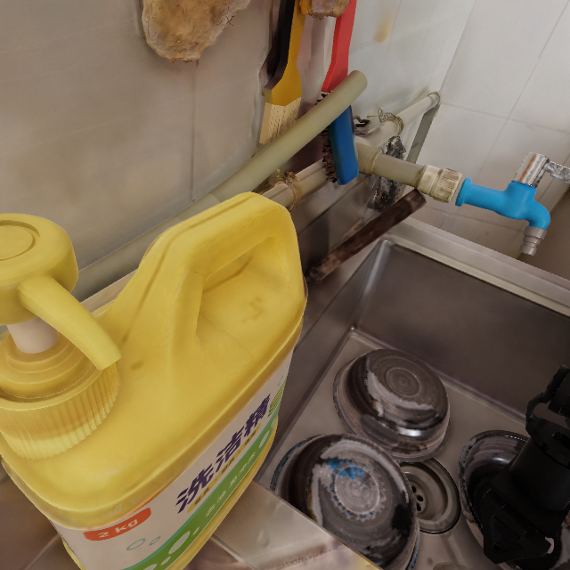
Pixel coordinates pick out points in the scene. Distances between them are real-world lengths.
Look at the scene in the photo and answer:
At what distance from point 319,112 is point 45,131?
21.1 cm

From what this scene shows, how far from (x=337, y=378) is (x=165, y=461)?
1.829ft

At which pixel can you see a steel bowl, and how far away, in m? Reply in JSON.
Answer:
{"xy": [376, 386], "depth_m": 0.596}

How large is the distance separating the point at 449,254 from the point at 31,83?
0.599m

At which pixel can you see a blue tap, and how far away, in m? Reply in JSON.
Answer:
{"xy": [503, 201], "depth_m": 0.392}

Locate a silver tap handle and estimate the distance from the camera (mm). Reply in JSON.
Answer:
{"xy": [538, 165], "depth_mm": 374}

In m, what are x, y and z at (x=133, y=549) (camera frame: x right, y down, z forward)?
(-0.066, 0.116, 0.165)

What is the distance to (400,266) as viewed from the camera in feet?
2.123

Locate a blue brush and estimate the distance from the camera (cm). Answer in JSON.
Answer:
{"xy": [339, 170], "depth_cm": 36.3}

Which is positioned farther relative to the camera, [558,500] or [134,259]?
[558,500]

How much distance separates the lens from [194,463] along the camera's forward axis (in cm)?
16.2

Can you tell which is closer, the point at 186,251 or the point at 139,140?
the point at 186,251

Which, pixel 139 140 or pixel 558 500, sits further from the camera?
pixel 558 500

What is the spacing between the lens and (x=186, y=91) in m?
0.240

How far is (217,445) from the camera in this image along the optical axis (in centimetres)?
17.6

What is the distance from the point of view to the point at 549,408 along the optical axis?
38.7 centimetres

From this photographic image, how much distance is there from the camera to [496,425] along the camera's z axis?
0.652 meters

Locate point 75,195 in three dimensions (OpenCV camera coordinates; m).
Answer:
(-0.113, -0.048, 0.204)

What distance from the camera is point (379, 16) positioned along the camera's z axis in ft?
1.502

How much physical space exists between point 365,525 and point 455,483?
209 millimetres

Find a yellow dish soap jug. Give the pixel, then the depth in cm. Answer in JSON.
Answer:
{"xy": [197, 388], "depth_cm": 14.6}

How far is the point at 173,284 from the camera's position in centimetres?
13.9
